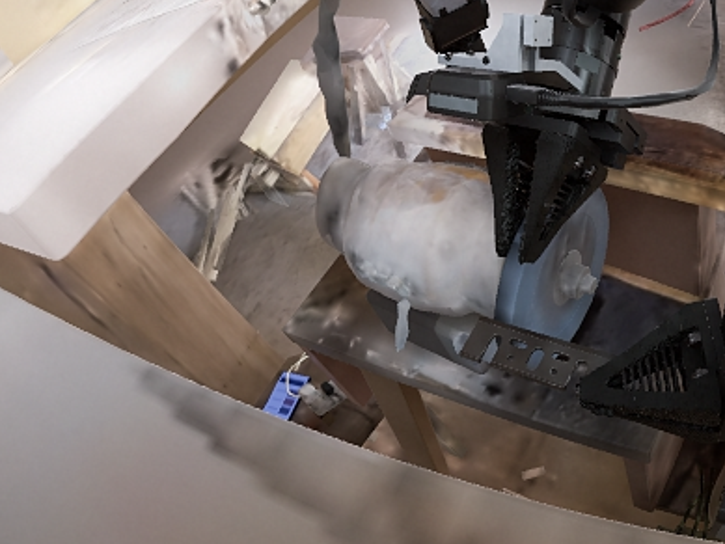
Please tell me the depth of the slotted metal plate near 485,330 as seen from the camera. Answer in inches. 14.2
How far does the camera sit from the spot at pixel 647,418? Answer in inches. 11.3
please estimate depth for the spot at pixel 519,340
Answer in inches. 13.6
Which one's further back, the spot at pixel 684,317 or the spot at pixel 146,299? spot at pixel 146,299
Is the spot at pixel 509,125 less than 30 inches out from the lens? Yep.
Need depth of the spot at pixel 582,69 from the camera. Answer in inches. 12.2
